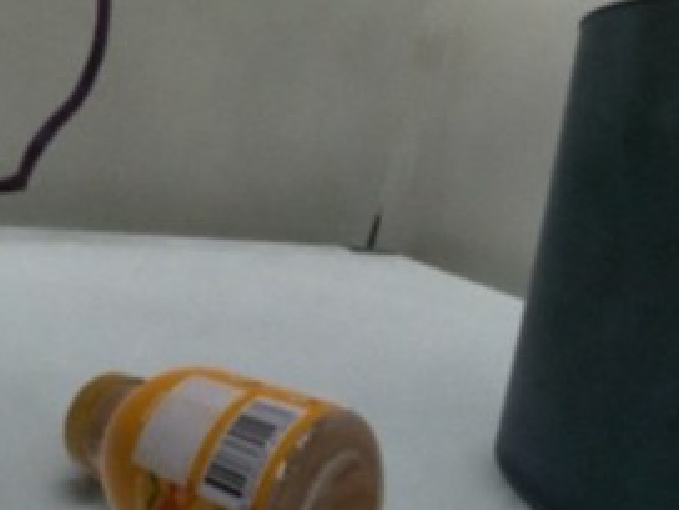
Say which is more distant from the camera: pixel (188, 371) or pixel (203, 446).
Pixel (188, 371).
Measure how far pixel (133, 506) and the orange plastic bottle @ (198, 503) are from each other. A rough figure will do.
Approx. 3 centimetres.
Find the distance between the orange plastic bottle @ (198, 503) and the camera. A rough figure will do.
Approx. 18 centimetres.
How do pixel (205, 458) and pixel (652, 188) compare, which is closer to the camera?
Pixel (205, 458).
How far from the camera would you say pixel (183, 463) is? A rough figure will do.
Approx. 19 centimetres.
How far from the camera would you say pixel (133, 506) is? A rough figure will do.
Approx. 20 centimetres.
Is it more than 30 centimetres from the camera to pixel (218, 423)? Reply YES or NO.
NO.
